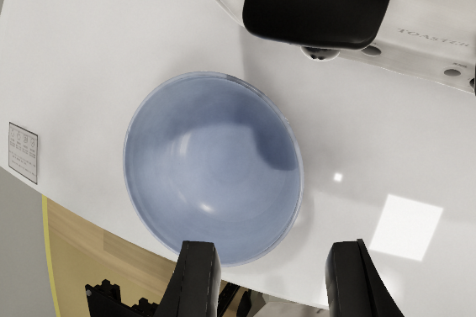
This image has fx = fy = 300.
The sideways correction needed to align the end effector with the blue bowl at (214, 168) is 4.7 cm left.
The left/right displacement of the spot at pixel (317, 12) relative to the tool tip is 1.5 cm right.
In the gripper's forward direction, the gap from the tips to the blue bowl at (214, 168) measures 11.4 cm.
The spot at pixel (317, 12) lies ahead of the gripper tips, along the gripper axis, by 4.2 cm.
